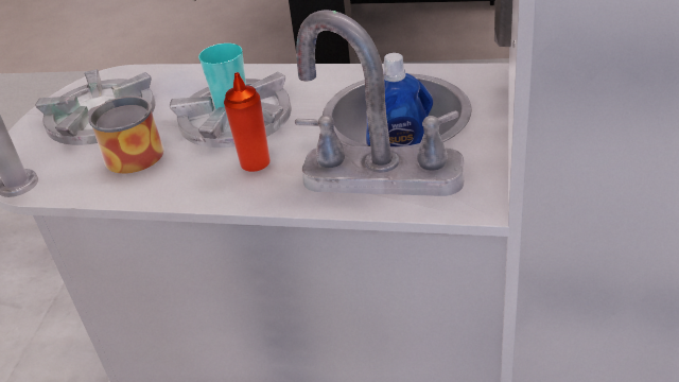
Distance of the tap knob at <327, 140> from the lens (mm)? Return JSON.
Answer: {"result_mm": 708}
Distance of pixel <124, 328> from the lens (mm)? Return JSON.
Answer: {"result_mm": 855}
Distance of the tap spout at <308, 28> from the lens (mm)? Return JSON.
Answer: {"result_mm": 671}
